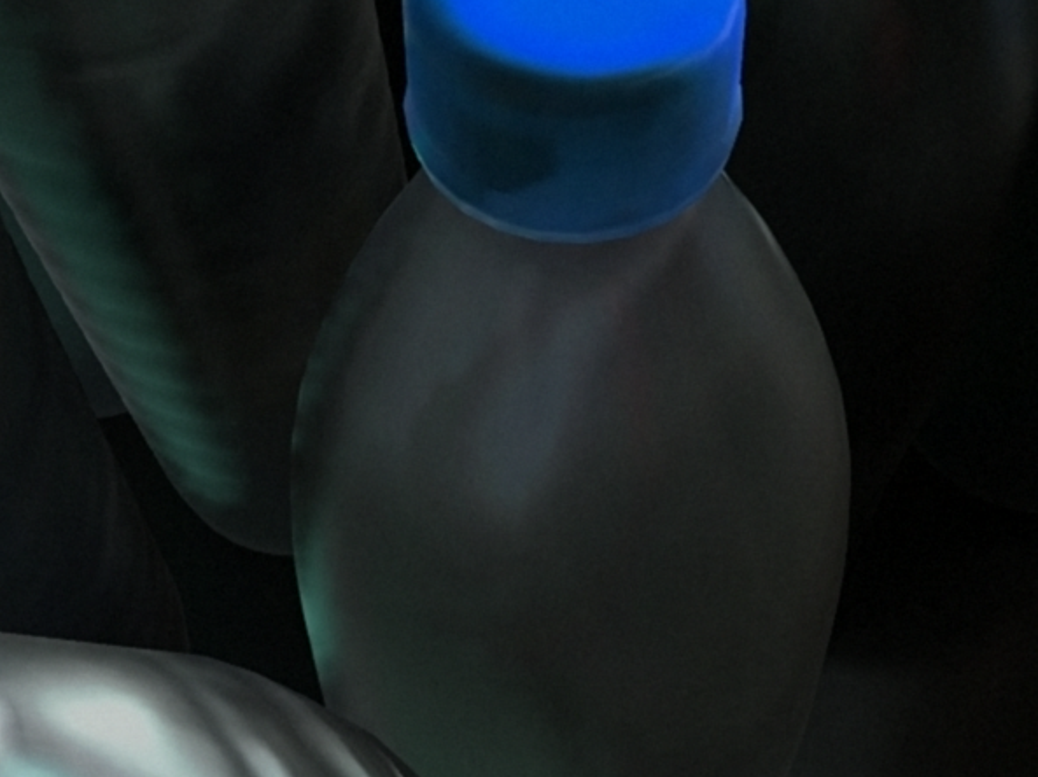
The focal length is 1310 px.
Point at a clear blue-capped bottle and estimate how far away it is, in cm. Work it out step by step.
Position in the image: (597, 711)
Edge pixels: (290, 448), (848, 448)
Apparent size = 848 - 290 = 558 px
Physical size ≈ 6.5 cm
Distance from the camera = focal length * physical size / apparent size = 1310 * 6.5 / 558 = 15.3 cm
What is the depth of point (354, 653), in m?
0.158
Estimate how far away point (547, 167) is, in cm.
10.9
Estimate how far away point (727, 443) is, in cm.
13.4
